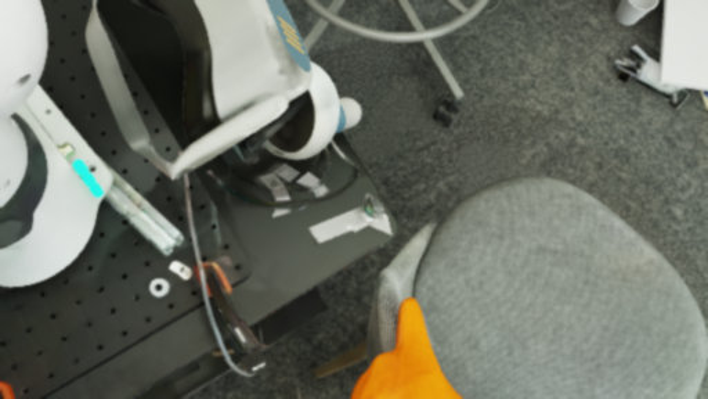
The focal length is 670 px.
Looking through the camera, the silver aluminium profile @ <132, 201> is about 0.689m away.
Seen from the camera, of the clamp @ <237, 330> and the surface at <555, 15> the further one is the surface at <555, 15>.
The headset @ <252, 92> lies at roughly 0.554m from the camera.
